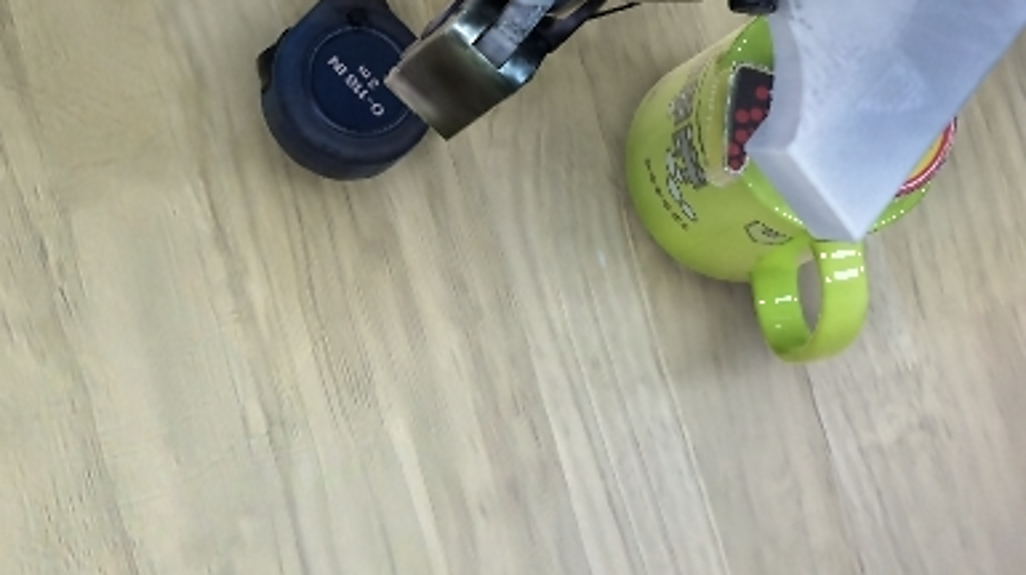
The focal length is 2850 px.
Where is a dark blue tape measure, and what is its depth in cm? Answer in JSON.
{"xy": [326, 129], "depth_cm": 99.6}
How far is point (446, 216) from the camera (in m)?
1.04
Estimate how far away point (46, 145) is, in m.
1.01
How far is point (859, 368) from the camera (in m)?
1.06
